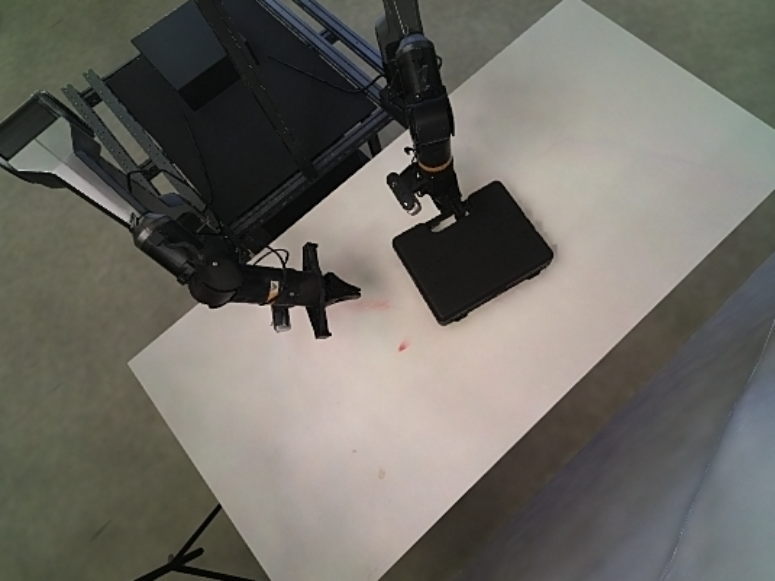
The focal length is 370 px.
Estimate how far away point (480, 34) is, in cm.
192.8
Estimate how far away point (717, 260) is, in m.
1.513
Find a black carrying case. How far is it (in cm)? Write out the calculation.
Pixel: (474, 278)
Endpoints: (415, 285), (528, 219)
Apparent span = √((528 − 415)² + (285 − 219)²) = 131 px
Real span ≈ 26.6 cm
Depth = focal length × real span ÷ apparent span = 370 × 26.6 ÷ 131 = 75.1 cm
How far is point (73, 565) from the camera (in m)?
1.456
